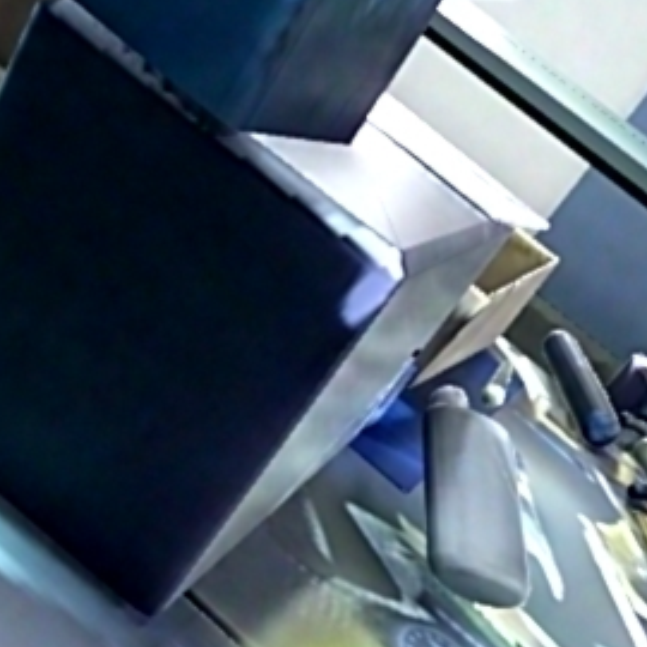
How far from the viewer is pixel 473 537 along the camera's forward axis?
0.290 metres

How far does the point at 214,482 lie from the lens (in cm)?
21.7

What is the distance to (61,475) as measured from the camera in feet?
0.751

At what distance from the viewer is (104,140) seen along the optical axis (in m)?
0.210

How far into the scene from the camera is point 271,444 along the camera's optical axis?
0.212 meters

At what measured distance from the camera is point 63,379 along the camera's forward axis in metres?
0.224

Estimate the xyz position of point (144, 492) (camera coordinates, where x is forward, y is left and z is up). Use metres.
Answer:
(0.223, 0.039, -0.037)

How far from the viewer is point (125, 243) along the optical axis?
0.698 feet

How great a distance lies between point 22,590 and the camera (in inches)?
8.57

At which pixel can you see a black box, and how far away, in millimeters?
[154,358], 216 millimeters
